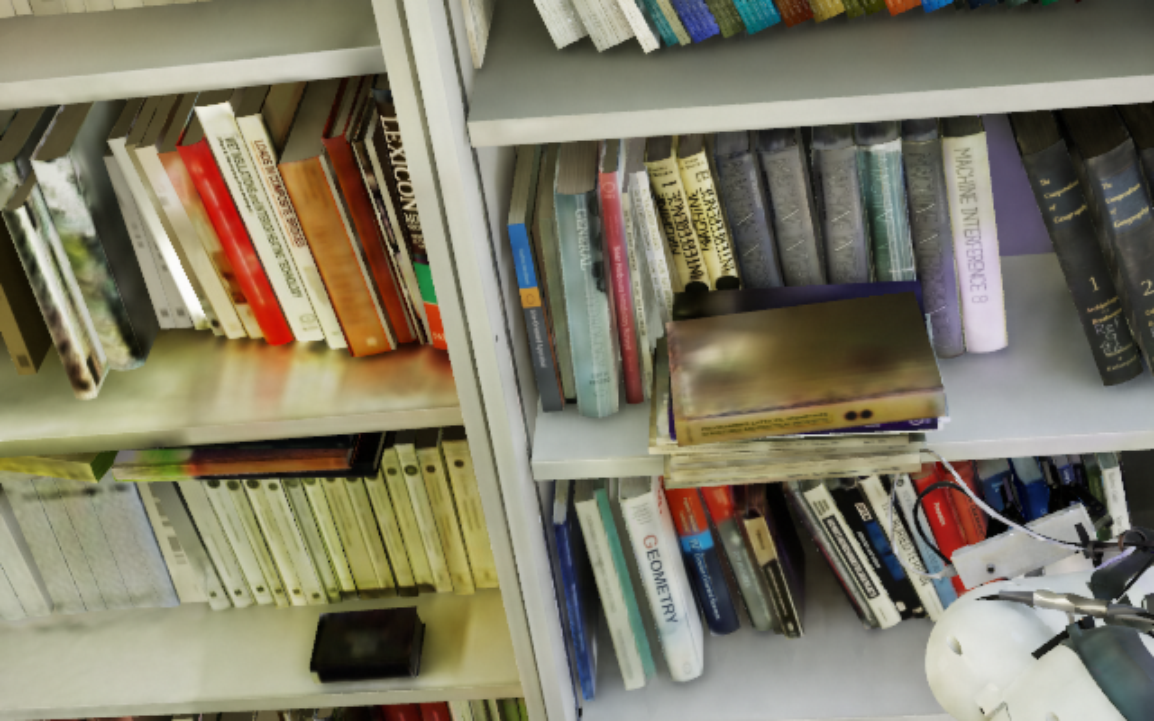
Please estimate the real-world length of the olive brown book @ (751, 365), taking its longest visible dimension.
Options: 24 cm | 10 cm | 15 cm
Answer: 24 cm
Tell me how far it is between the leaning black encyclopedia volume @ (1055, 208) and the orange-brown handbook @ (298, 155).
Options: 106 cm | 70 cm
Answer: 70 cm
